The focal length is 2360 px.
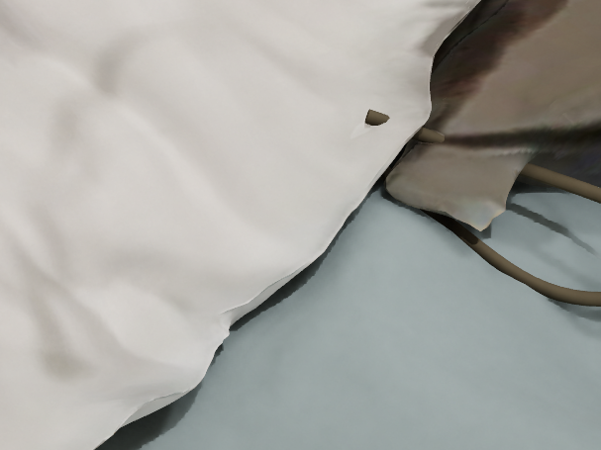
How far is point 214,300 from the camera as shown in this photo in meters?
0.45

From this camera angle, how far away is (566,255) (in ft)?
1.59

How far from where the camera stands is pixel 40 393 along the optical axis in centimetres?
41.7

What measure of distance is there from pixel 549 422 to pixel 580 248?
0.07 meters

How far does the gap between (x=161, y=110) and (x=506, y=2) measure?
8.4 centimetres

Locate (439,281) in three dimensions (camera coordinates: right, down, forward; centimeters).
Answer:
(2.7, 1.1, 46.2)

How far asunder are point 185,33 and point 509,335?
0.296ft

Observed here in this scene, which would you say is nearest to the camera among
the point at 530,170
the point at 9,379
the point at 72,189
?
the point at 9,379

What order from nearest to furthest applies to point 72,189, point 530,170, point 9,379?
point 9,379
point 72,189
point 530,170

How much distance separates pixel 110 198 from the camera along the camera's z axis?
443 mm

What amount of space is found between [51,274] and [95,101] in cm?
4.2

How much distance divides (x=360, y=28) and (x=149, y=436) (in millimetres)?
107

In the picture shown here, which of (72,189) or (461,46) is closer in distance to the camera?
(72,189)

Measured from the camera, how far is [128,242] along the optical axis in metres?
0.44

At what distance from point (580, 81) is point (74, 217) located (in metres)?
0.11

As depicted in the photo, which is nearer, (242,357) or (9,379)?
(9,379)

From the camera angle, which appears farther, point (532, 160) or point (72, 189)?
point (532, 160)

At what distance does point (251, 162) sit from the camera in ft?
1.53

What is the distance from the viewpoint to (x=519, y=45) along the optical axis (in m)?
0.49

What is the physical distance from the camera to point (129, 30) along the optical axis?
0.47m

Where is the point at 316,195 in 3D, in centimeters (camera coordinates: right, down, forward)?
(0.3, -0.6, 46.3)

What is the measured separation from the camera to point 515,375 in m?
0.45

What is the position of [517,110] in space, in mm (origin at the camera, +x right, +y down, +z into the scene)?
(44, -23, 479)
